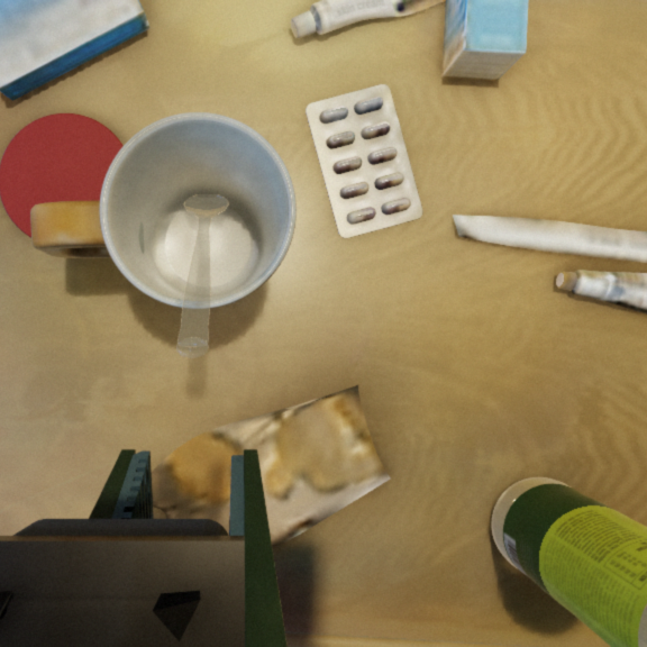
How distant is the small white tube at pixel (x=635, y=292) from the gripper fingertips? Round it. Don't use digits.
fourteen inches
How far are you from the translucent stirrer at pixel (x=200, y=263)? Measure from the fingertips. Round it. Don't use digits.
six inches
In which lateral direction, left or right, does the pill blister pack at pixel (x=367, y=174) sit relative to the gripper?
right
